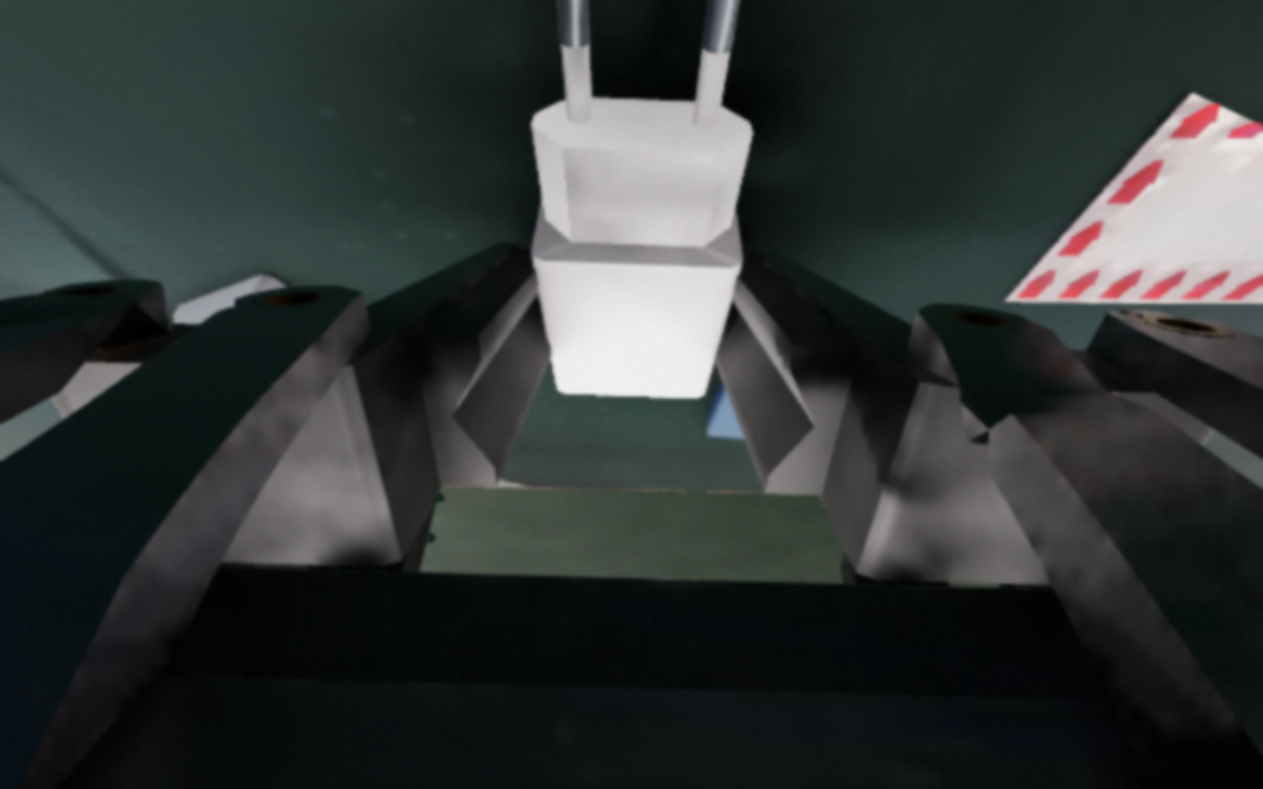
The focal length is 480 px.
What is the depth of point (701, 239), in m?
0.083
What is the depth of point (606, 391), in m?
0.115
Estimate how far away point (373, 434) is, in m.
0.046
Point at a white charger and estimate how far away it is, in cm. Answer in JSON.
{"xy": [673, 178], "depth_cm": 7.4}
